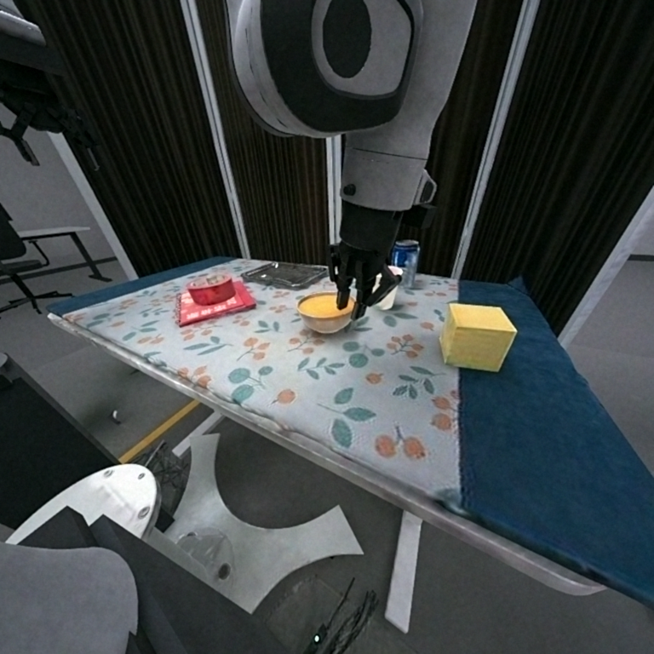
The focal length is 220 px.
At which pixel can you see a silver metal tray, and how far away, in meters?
[284, 269], 0.804 meters

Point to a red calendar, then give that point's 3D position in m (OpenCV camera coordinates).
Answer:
(188, 314), at (-0.319, -0.028, 0.496)

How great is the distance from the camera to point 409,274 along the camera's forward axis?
571 mm

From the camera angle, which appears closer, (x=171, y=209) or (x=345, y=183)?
(x=345, y=183)

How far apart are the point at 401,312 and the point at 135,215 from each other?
1117 millimetres

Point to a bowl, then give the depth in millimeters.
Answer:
(317, 324), 380 millimeters

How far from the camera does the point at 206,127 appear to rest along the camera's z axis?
842 mm

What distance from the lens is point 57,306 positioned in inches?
23.71

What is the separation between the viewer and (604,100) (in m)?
0.363

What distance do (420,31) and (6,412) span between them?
0.712 m

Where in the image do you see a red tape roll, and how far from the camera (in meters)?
(214,295), 0.521 meters

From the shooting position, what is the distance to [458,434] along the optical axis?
23.5 centimetres

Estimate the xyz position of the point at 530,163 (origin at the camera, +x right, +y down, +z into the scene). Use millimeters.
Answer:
(478, -384, 507)

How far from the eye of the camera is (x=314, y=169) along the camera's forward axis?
2.605 ft

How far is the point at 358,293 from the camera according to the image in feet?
1.071

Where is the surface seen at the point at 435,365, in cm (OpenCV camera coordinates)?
(16.5, 5.9, 32.8)

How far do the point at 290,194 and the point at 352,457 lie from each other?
95.1cm

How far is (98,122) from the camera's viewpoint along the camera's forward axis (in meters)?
0.738

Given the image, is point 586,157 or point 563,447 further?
point 586,157

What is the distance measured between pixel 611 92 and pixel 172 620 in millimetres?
841

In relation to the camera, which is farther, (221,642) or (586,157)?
(586,157)

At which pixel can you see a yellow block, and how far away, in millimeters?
[473, 345], 300 millimeters
